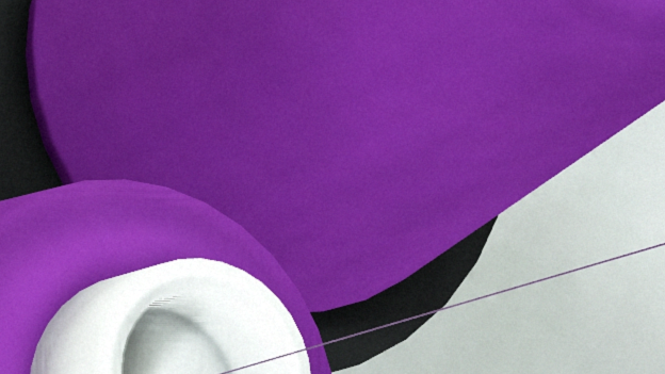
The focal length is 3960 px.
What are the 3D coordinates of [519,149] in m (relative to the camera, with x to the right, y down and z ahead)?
(0.023, -0.004, 0.477)

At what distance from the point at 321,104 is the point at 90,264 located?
0.261 ft

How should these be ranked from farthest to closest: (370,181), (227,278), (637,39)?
(370,181) → (637,39) → (227,278)

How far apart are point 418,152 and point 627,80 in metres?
0.04

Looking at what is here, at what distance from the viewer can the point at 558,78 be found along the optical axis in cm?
45.7

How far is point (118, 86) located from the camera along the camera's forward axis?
510 mm

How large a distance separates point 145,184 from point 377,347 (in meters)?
0.14

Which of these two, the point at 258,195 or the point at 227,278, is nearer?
the point at 227,278

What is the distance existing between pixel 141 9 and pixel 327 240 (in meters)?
0.04

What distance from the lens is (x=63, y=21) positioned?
1.706 feet

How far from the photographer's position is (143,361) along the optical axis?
40.5 cm

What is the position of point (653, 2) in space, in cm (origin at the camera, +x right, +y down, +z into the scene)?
(3.6, -2.1, 44.8)

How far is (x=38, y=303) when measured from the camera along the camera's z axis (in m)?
0.40

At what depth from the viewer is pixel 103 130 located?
1.691ft

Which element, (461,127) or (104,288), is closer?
(104,288)

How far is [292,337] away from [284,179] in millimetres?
98

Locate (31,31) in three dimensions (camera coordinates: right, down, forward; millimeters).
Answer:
(-40, -21, 530)

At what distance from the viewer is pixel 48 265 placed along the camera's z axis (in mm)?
406

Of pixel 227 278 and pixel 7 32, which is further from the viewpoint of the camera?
pixel 7 32

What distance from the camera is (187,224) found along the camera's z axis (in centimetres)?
41.6

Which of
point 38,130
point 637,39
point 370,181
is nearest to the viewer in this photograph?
point 637,39

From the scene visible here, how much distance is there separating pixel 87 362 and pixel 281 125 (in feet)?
0.34

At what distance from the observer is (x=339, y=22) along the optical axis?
470 millimetres
